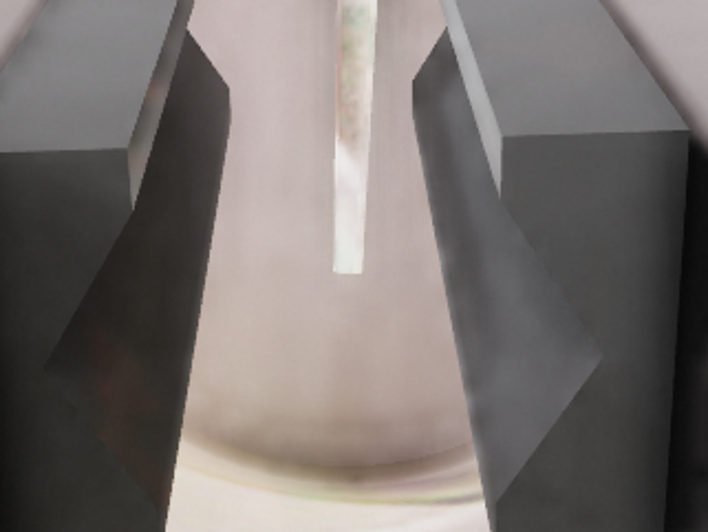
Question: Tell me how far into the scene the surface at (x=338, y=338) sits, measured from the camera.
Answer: 182 mm

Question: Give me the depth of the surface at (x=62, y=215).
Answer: 66 mm

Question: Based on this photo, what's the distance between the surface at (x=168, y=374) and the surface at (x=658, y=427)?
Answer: 26 mm

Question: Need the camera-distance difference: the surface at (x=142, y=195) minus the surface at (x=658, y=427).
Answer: 25 mm

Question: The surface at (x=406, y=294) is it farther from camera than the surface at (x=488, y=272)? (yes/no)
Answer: yes

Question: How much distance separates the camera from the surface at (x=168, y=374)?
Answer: 82 mm

